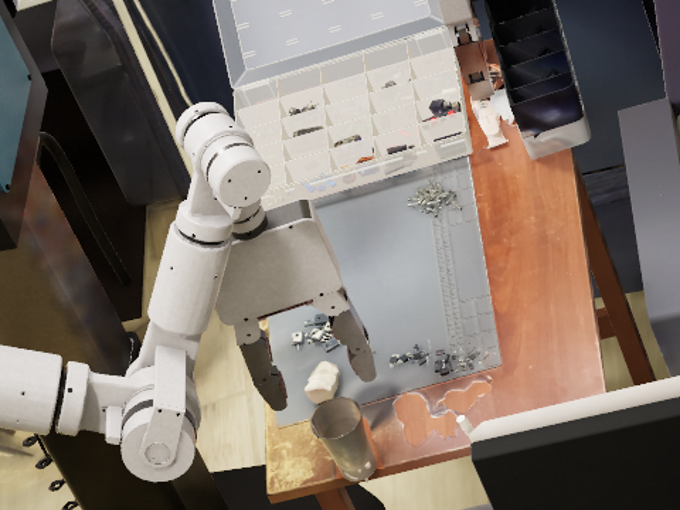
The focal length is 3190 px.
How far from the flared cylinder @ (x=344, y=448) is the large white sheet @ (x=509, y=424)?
I'd say 0.35 m.
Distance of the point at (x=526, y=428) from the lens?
The point at (x=526, y=428) sits about 3.70 m away.
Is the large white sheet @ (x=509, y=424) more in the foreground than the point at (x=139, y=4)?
Yes.
